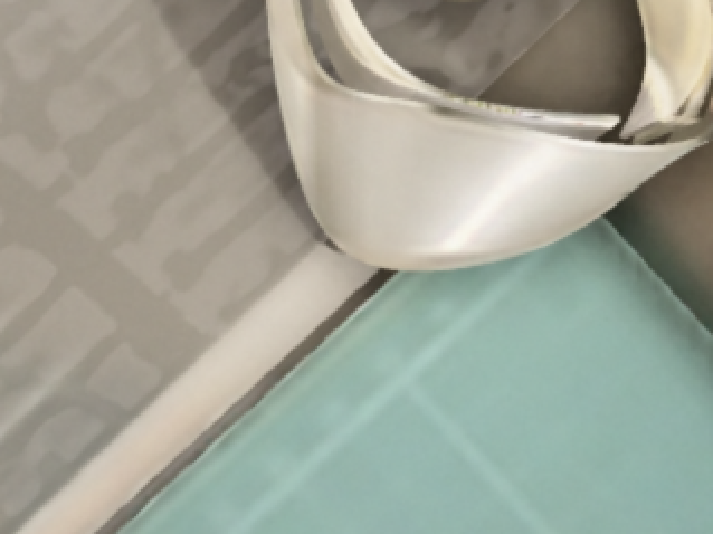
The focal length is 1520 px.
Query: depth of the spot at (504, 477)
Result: About 205 millimetres
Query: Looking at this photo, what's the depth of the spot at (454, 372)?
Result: About 205 millimetres
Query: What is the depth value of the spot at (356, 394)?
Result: About 204 millimetres
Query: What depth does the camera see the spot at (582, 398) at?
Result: About 206 millimetres
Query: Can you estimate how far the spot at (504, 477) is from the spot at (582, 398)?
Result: About 15 millimetres
